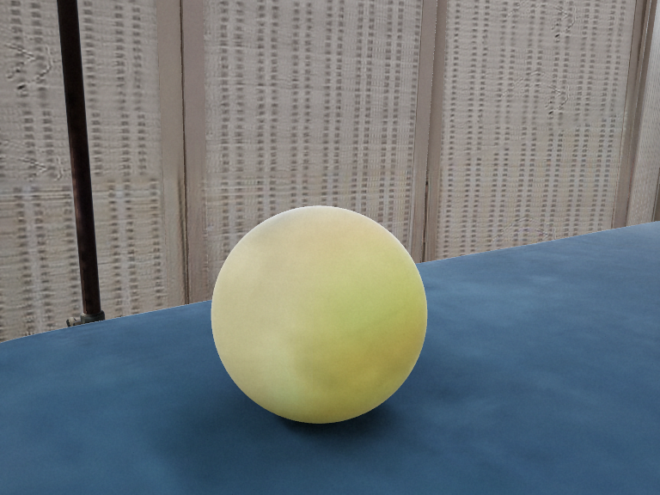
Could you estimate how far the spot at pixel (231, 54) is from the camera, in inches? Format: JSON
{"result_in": 31.6}
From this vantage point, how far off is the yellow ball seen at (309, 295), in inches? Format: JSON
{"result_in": 4.5}
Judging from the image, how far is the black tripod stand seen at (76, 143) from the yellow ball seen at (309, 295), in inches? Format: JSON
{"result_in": 19.0}
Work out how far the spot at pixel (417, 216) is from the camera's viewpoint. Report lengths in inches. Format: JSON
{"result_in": 40.5}
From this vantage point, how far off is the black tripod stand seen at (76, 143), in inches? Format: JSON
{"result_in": 20.0}
